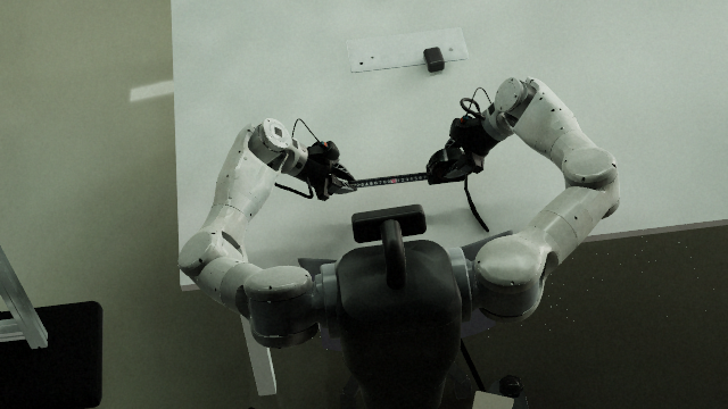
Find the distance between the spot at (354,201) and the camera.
Roughly 2.8 metres
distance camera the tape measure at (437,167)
Roughly 2.6 metres
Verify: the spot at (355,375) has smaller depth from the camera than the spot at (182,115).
Yes
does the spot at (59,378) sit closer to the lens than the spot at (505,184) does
No
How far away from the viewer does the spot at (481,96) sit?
Roughly 2.9 metres
